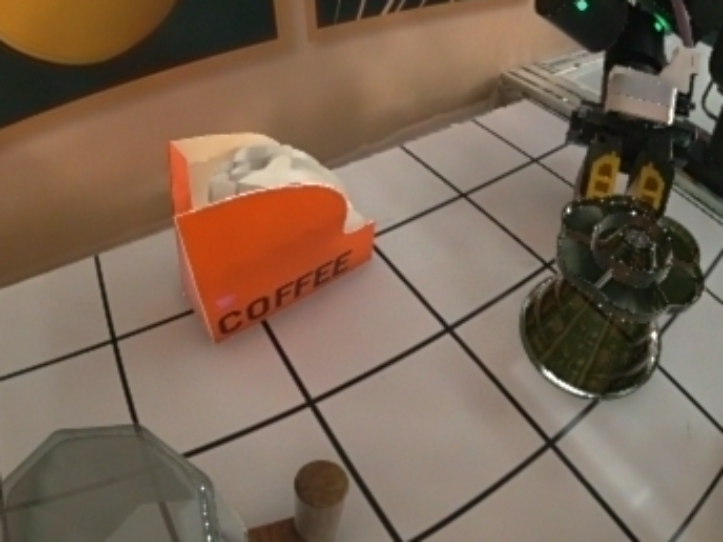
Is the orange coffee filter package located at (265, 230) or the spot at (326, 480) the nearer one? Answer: spot at (326, 480)
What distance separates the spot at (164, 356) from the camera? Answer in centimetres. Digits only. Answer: 28
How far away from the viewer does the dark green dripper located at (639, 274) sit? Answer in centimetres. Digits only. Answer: 22
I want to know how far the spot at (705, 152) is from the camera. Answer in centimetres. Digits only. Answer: 40
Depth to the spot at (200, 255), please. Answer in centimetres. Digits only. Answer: 21
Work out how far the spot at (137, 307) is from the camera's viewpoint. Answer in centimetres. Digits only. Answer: 31
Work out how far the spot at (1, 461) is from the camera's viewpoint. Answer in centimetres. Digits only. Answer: 21
